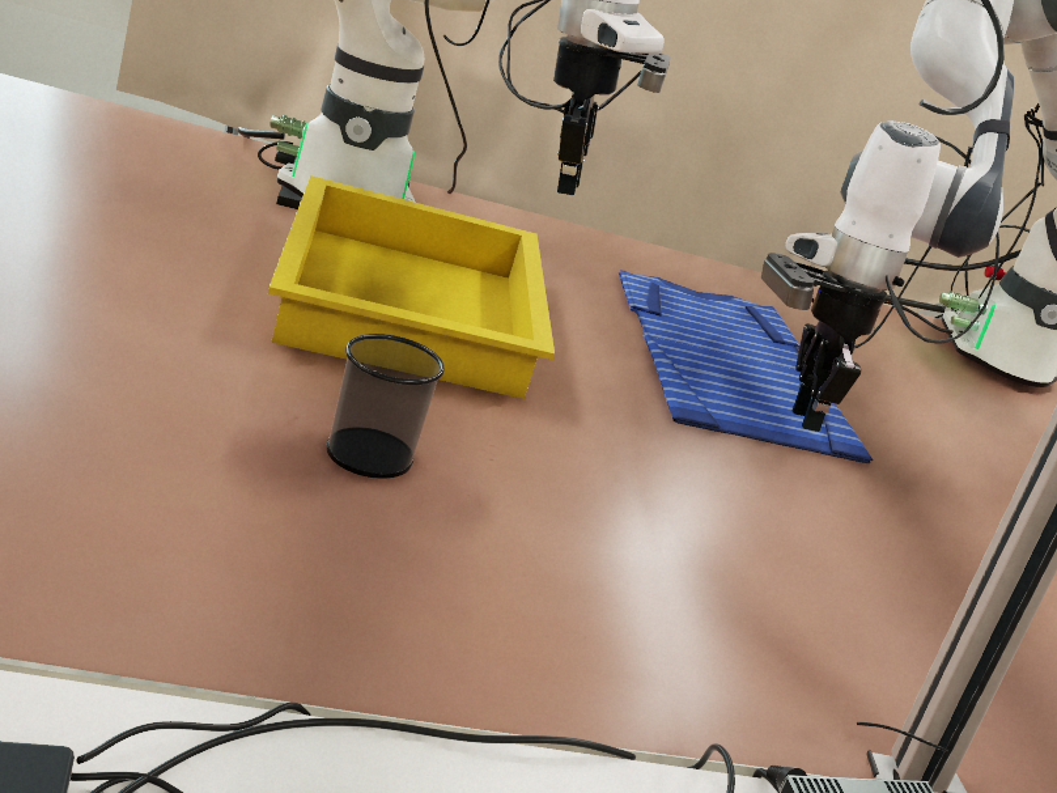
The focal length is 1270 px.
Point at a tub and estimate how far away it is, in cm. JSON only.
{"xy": [364, 271], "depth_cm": 155.2}
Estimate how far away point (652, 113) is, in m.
2.686
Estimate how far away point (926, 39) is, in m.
1.572
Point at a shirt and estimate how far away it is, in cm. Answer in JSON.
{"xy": [707, 370], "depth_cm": 161.1}
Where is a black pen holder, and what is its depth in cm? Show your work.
Pixel: (386, 446)
Edge pixels: (371, 477), (399, 336)
Size in pixels = sqrt((399 - 371)**2 + (477 - 336)**2) = 144 px
True size ~ 13.3 cm
Distance = focal length * true size / size in pixels = 1270 * 13.3 / 144 = 117.3 cm
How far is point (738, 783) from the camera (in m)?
0.927
